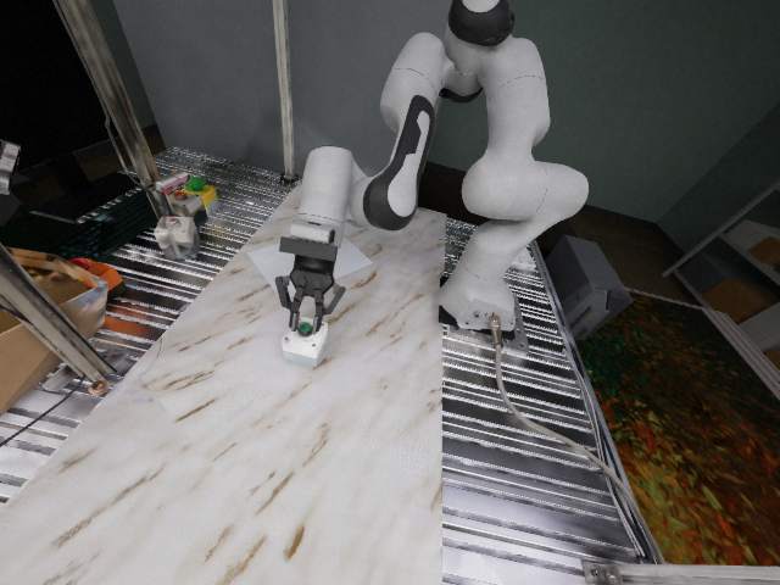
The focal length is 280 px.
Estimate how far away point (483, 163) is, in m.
0.49
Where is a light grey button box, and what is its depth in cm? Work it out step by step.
Location: (178, 229)
Opposite edges: (177, 216), (177, 258)
Size in pixels = 258 - 216 = 42 px
True size ≈ 10.4 cm
Depth = focal length * true size / size in pixels = 280 * 10.4 / 42 = 69.3 cm
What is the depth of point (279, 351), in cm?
60.8
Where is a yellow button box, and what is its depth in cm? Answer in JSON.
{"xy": [204, 190], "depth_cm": 83.7}
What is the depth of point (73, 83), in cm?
73.2
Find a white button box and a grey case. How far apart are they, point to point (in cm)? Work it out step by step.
White button box: at (296, 346), depth ≈ 54.1 cm
Grey case: at (575, 277), depth ≈ 89.6 cm
Offset across the image ≈ 79.4 cm
Depth offset = 89.6 - 54.1 = 35.5 cm
Total distance = sqrt(offset across the image^2 + depth offset^2) = sqrt(79.4^2 + 35.5^2) = 87.0 cm
